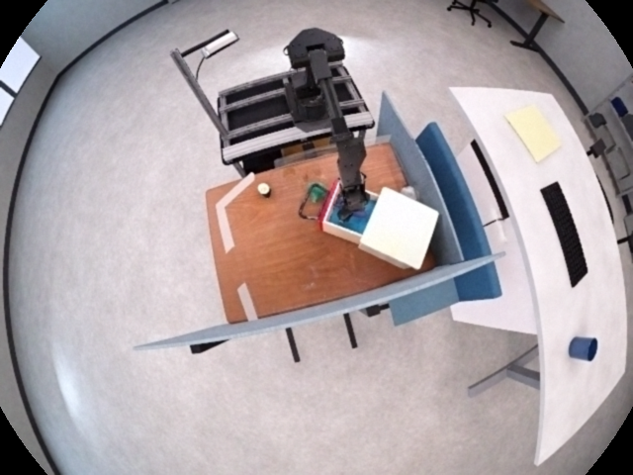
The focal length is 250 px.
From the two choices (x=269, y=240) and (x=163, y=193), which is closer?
(x=269, y=240)

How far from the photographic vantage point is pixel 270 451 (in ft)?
3.475

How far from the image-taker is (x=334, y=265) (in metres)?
0.624

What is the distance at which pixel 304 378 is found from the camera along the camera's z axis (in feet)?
3.813

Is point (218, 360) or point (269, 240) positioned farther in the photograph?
point (218, 360)

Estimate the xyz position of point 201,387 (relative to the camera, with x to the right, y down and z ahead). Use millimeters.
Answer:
(-678, 882, 1160)

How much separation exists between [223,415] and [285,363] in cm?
54.3

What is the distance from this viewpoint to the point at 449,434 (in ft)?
3.352

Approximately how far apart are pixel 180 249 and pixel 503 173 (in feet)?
5.295

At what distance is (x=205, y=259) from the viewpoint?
132.0cm

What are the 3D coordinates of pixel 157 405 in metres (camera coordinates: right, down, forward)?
(-1.049, 1.107, 1.128)

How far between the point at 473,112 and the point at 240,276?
907 millimetres

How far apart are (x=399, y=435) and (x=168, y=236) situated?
6.064 feet

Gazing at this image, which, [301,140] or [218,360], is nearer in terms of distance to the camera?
[301,140]

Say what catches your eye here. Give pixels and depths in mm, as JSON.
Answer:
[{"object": "mug", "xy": [572, 350], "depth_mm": 440}, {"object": "keyboard", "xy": [573, 248], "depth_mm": 518}, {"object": "drawer cabinet", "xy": [386, 229], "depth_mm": 534}]

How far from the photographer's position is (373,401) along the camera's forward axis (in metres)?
1.115

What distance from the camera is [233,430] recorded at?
1.095 meters

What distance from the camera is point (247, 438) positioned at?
108.2 centimetres
